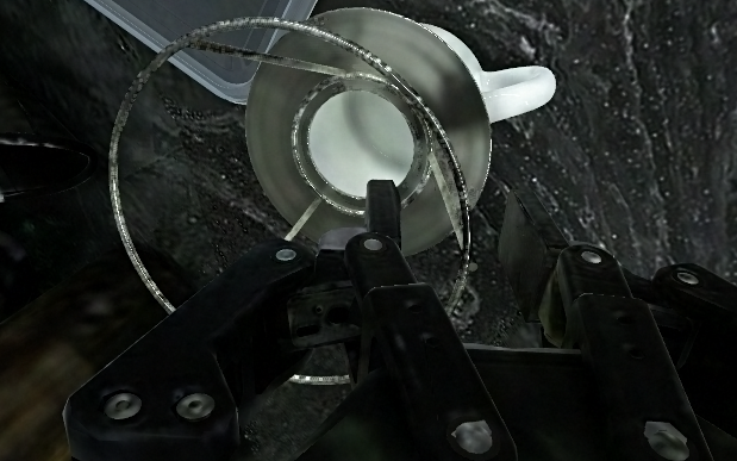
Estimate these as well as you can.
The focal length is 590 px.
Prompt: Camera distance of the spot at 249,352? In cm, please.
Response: Somewhere near 10.8 cm.

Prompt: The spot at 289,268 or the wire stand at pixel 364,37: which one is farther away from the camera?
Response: The wire stand at pixel 364,37 is further away.

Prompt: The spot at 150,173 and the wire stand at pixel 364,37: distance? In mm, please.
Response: Around 220 mm, point to point.

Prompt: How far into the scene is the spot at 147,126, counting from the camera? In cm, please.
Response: Somewhere near 36.7 cm.

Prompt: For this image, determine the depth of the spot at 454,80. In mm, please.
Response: 212 mm or so.

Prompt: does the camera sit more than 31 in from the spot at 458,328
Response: no

